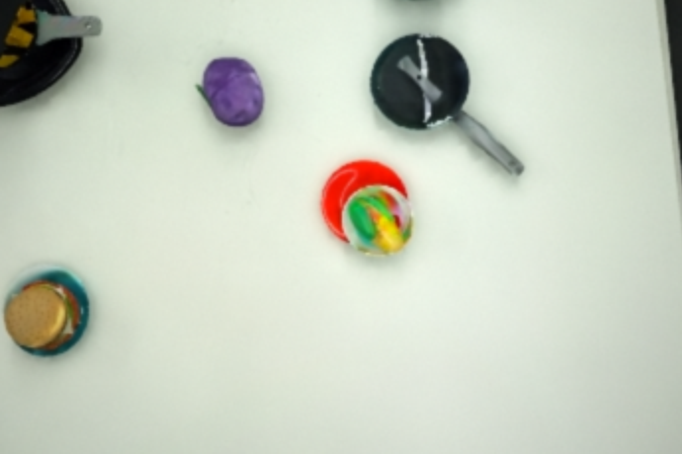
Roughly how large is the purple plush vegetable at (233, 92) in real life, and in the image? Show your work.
Real size ~ 8.5 cm
Edge pixels: (213, 60), (253, 122)
Apparent size = sqrt((253 - 213)**2 + (122 - 60)**2) = 74 px
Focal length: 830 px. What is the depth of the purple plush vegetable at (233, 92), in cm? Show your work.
Depth = focal length * real size / apparent size = 830 * 8.5 / 74 = 95.3 cm
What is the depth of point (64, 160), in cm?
102.0
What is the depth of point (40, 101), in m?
1.033
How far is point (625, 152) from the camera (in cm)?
95.4
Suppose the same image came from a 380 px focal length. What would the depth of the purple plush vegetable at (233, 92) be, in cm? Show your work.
Depth = focal length * real size / apparent size = 380 * 8.5 / 74 = 43.6 cm
